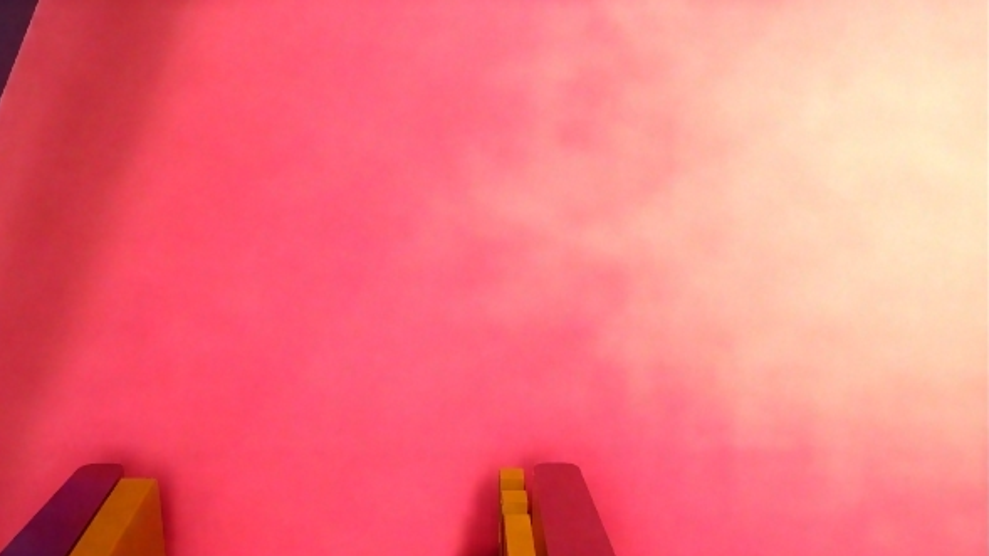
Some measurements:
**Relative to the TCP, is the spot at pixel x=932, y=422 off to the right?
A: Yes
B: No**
A

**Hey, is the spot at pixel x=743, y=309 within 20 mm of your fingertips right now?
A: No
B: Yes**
A

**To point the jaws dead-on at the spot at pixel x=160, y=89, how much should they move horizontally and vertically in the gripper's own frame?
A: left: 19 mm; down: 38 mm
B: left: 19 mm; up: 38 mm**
B

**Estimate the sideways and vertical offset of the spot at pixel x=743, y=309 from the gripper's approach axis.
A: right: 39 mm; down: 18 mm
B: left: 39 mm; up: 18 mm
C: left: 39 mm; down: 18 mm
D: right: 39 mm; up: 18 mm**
D

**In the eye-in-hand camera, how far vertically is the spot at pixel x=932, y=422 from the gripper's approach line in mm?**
up: 8 mm

